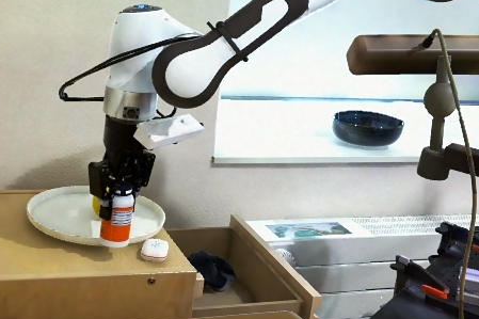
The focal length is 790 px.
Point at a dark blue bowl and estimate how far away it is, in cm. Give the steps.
Pixel: (376, 128)
Edges: (332, 128), (402, 128)
Apparent size = 402 − 332 = 70 px
True size ≈ 17.7 cm
Depth = focal length × true size / apparent size = 790 × 17.7 / 70 = 199.8 cm
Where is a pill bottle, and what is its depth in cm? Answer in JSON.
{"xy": [120, 221], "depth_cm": 130.4}
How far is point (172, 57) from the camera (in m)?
1.137
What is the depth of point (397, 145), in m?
2.091
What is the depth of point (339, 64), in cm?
229.1
